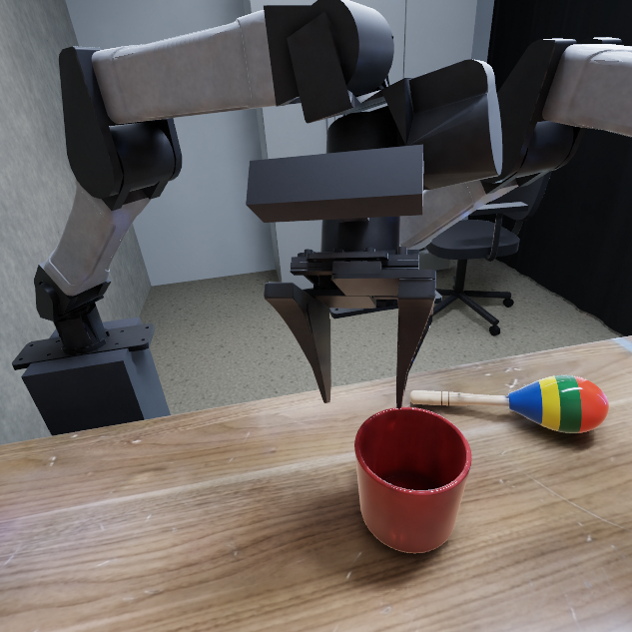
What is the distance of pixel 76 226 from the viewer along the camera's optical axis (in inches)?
18.61

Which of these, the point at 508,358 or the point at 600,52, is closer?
the point at 600,52

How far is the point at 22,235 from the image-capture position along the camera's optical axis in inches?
56.34

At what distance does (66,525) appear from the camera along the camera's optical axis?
362 mm

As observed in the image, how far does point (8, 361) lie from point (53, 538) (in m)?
1.150

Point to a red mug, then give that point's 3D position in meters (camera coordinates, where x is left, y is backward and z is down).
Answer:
[390,463], at (-0.070, -0.376, 0.138)

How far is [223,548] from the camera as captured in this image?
0.334 meters

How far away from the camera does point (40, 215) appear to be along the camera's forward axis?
157.7cm

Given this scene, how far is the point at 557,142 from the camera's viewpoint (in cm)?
39.0

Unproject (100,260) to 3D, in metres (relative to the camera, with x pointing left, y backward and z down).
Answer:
(0.272, -0.507, -0.070)

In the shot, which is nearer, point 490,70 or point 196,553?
point 490,70

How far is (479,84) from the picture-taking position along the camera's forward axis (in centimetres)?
23.4

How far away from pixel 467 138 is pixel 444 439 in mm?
234

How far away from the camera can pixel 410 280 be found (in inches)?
9.10

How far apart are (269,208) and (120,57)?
236mm

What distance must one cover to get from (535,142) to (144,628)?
20.23 inches

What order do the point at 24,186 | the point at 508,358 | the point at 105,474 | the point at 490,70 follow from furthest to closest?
the point at 24,186, the point at 508,358, the point at 105,474, the point at 490,70

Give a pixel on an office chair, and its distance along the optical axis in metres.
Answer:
(487, 247), 1.979 metres

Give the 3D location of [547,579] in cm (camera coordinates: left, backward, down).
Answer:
(-17.2, -29.9, 19.6)
